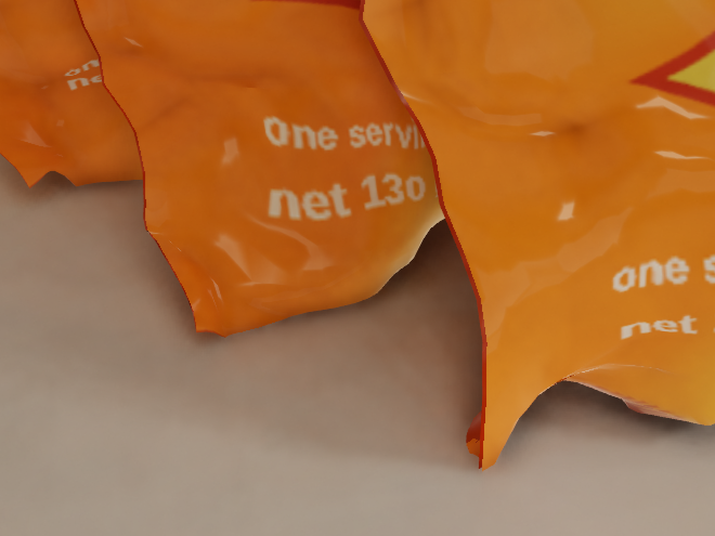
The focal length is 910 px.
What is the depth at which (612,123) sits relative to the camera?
0.335ft

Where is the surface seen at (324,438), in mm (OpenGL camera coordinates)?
(-4, -23, -121)

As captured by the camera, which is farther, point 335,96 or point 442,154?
point 335,96

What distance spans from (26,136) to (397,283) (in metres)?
0.08

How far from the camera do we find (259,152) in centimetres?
13.9

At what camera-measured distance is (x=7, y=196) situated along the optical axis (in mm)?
174

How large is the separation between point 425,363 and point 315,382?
17mm

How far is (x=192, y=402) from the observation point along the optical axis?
0.417 ft

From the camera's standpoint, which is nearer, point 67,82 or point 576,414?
point 576,414

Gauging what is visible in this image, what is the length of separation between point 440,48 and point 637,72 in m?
0.02

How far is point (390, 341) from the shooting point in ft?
0.45

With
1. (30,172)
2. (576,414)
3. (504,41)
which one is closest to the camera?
(504,41)

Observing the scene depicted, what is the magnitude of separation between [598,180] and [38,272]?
0.10 meters

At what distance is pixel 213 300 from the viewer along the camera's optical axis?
0.14 m

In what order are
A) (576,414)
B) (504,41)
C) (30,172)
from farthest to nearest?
1. (30,172)
2. (576,414)
3. (504,41)

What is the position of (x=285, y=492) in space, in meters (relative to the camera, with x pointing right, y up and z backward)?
(-0.009, -0.028, -0.113)

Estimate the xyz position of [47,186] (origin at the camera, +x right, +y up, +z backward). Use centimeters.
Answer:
(-6.0, 1.6, -17.8)

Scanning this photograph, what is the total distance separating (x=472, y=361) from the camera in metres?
0.14

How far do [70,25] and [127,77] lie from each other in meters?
0.04

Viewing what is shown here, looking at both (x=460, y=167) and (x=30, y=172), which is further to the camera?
(x=30, y=172)

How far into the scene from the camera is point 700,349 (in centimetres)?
11.1

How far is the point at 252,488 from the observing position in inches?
4.48
